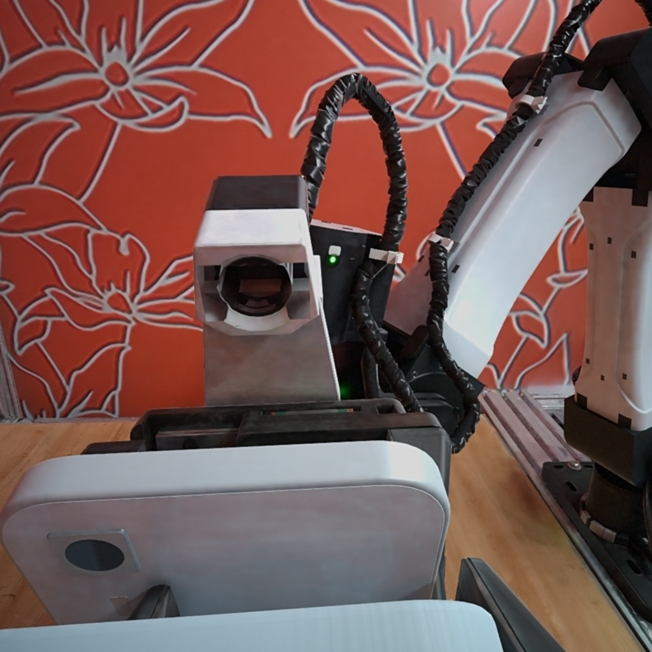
[INFO] depth at the spot at pixel 410,245: 70 cm
[INFO] real distance the spot at pixel 425,6 to the spot at pixel 86,325: 63 cm
[INFO] the spot at pixel 333,86 to the spot at pixel 228,342 dist: 11 cm
[INFO] viewer distance to the spot at pixel 86,325: 73 cm
[INFO] 3D distance between the spot at pixel 392,431 and the spot at pixel 280,542: 9 cm
[INFO] depth to the spot at pixel 280,542: 8 cm
